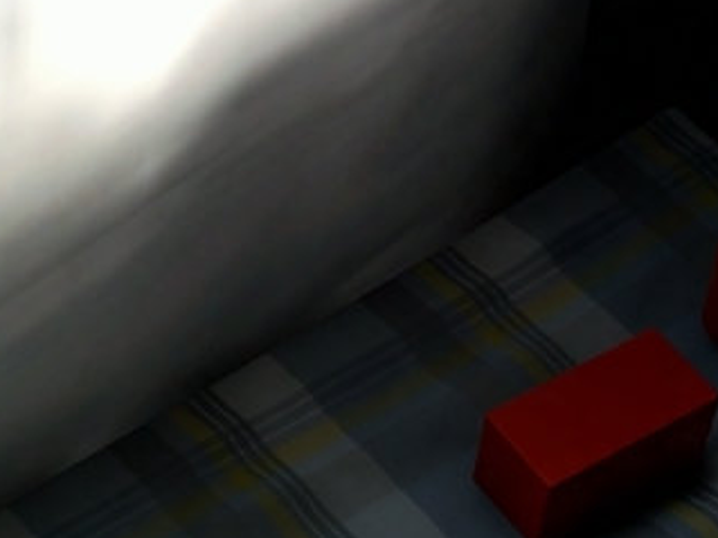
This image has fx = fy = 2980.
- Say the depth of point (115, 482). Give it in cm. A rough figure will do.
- approximately 80 centimetres
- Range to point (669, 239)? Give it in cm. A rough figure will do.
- approximately 88 centimetres
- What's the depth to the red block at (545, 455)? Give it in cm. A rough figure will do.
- approximately 79 centimetres
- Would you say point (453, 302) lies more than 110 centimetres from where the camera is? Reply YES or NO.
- NO
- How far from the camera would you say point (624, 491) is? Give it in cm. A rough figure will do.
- approximately 81 centimetres
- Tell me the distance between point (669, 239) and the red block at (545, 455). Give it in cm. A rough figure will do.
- approximately 12 centimetres
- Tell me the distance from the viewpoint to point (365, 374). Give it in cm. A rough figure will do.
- approximately 83 centimetres
